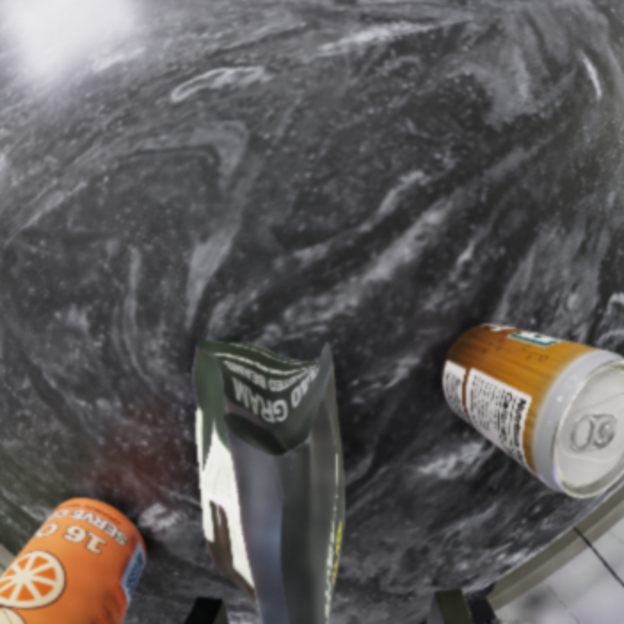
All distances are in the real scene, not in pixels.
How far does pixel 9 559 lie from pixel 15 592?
0.473 feet

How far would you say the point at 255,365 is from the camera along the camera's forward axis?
17.5 centimetres

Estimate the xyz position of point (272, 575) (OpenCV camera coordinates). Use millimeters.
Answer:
(-7, 48, 62)

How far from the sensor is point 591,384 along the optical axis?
0.114 meters

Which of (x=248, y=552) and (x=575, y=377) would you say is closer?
(x=248, y=552)

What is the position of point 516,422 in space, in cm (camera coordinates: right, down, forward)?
(7.7, 4.1, 13.3)

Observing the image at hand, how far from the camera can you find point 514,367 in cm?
14.6

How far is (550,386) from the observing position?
4.75 inches

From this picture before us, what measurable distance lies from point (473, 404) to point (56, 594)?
0.683 feet

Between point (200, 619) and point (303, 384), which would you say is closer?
point (200, 619)

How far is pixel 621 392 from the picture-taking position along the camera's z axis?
0.115 meters

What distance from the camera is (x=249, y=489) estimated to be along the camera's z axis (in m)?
0.063

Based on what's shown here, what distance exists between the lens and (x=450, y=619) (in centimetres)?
7.3

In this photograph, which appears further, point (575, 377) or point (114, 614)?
point (114, 614)

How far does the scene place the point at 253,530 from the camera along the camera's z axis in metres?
0.061

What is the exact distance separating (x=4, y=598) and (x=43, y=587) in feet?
0.065
